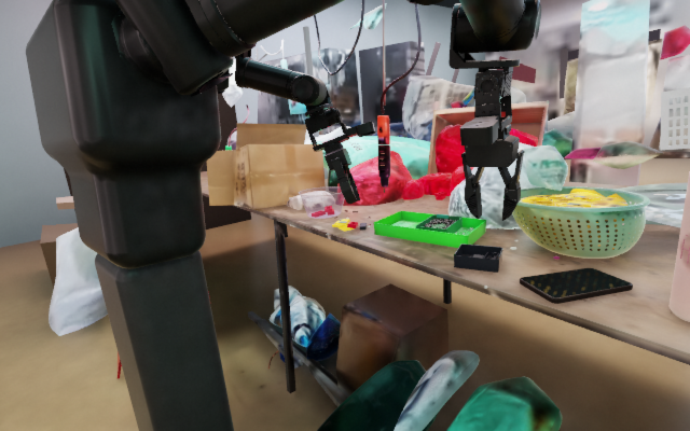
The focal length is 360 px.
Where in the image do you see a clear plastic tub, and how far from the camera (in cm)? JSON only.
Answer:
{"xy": [315, 198], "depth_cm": 114.0}

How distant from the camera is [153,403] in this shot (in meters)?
0.619

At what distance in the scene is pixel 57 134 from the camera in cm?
52.2

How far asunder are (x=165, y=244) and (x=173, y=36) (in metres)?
0.305

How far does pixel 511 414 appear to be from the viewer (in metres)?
0.770

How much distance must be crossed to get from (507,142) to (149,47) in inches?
21.18

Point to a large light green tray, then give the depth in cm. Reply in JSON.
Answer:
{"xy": [385, 227], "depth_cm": 93.4}

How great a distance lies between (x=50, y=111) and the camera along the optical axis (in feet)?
1.758

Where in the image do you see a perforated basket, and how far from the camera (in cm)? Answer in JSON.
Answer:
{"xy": [637, 228], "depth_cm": 66.2}

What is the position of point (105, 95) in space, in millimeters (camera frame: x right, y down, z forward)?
(-297, -149, 448)

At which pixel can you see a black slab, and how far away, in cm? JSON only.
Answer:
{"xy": [561, 281], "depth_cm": 60.3}

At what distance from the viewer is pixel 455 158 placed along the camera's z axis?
1.448 meters

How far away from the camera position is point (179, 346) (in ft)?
2.067

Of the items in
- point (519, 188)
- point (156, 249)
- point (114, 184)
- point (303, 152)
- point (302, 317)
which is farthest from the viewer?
point (302, 317)

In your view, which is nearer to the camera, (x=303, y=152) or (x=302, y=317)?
(x=303, y=152)

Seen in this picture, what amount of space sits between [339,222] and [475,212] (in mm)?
431

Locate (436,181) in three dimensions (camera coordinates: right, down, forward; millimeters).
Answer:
(344, -128, 1370)

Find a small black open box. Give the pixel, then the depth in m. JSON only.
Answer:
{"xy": [463, 261], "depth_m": 0.703}

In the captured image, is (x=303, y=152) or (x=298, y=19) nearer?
(x=298, y=19)

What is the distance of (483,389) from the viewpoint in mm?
874

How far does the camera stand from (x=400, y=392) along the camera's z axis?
1048 millimetres

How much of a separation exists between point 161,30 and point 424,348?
115.9cm
